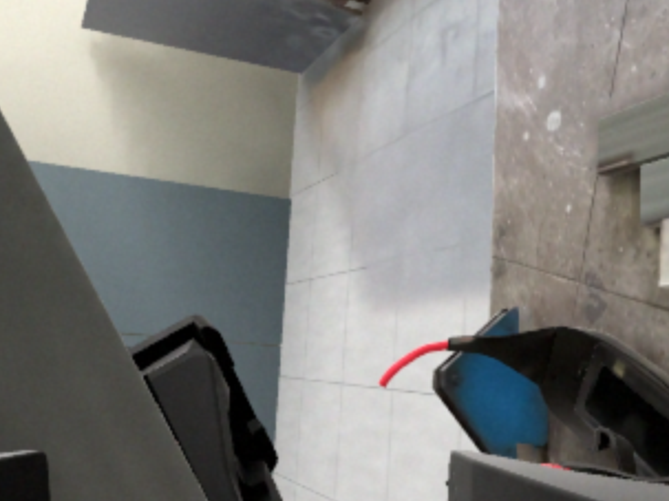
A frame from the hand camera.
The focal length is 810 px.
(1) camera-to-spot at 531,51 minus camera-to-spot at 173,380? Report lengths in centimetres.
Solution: 40.1
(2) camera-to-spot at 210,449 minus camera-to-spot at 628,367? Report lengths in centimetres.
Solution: -26.1
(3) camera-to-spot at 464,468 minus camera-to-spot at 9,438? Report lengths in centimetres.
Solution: -6.9
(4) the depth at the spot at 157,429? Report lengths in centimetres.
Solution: 17.3
